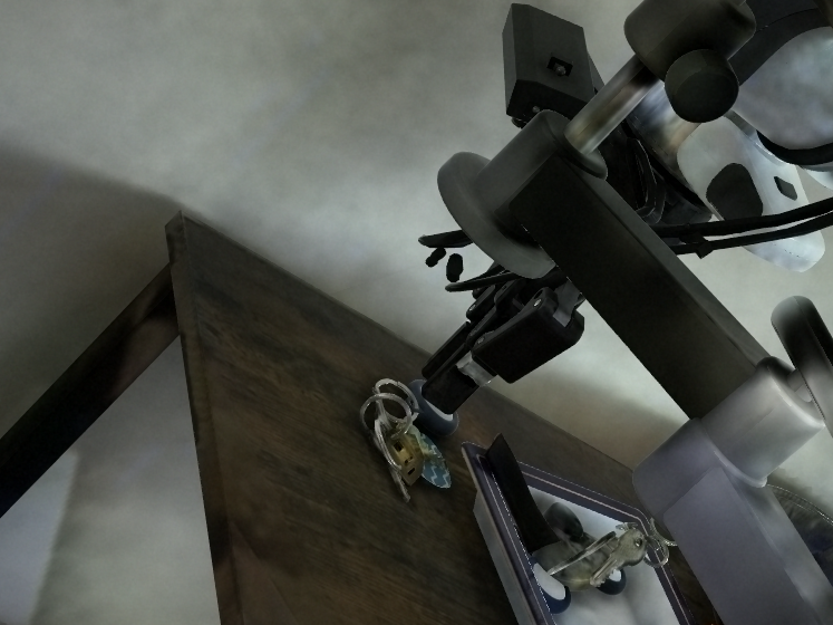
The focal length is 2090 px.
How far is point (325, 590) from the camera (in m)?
1.00
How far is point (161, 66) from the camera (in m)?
1.11
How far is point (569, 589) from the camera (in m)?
1.16
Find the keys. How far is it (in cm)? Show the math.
Pixel: (407, 442)
Edges: (369, 398), (421, 475)
Apparent span = √((421 − 369)² + (475 − 398)²) = 93 px
Real span ≈ 5.2 cm
Depth = focal length × real span ÷ apparent span = 2090 × 5.2 ÷ 93 = 116.9 cm
